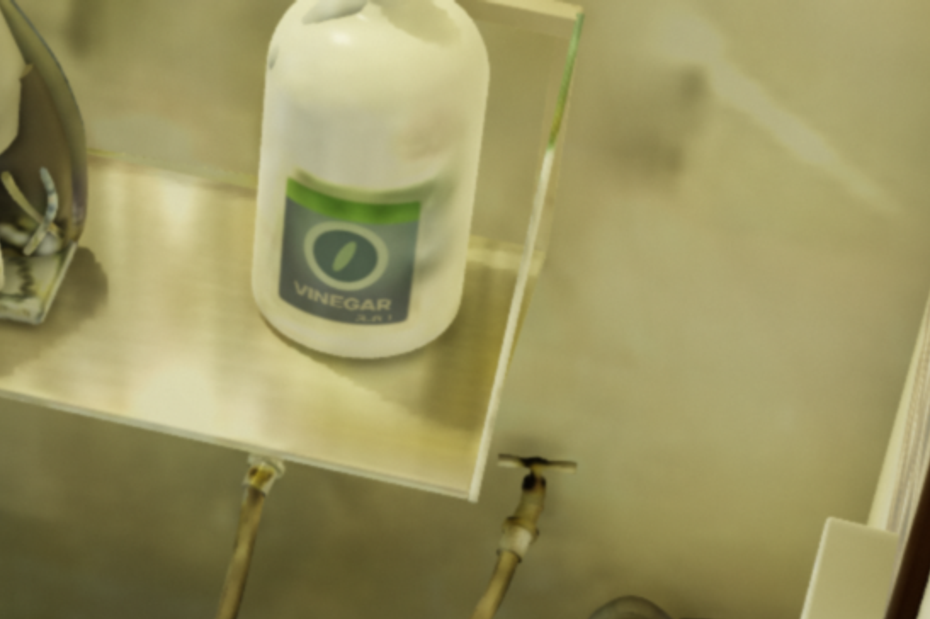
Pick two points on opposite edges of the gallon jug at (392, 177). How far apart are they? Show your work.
Actual size ≈ 14.6 cm
Edge pixels: (260, 168), (475, 184)
Size in the image = sqrt((475 - 260)^2 + (184 - 168)^2) = 216 px
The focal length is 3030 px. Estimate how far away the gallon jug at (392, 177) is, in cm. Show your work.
Depth = focal length * actual size / size in the image = 3030 * 14.6 / 216 = 204.8 cm
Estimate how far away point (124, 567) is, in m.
2.51
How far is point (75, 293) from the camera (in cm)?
212.9
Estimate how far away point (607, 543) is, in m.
2.38
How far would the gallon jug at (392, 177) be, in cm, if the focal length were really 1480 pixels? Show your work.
Depth = focal length * actual size / size in the image = 1480 * 14.6 / 216 = 100.0 cm
